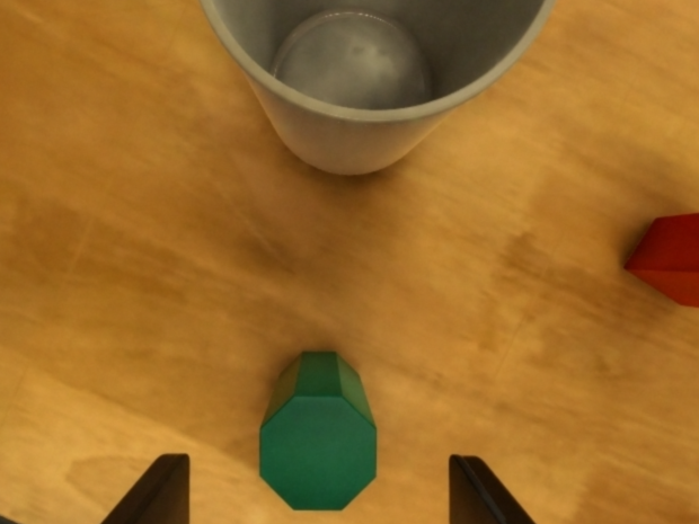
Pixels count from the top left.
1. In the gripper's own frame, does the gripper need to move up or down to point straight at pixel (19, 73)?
Up
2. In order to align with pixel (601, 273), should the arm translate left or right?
Right
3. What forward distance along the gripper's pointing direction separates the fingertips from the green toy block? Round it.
0.01 m
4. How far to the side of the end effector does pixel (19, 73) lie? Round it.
Left 0.14 m
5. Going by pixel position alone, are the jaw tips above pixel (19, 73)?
No
